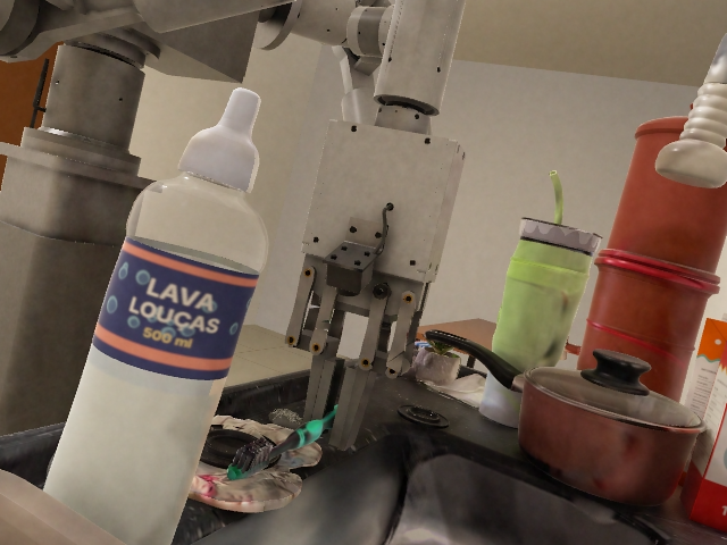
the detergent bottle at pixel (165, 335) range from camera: 9.3 inches
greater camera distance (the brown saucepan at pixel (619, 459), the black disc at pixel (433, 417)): the black disc
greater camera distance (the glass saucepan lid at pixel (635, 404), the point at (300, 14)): the point at (300, 14)
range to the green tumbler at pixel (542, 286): 29.8 inches
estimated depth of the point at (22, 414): 27.0 inches
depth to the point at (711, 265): 39.7 inches
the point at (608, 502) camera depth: 24.3 inches
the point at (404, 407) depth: 29.4 inches
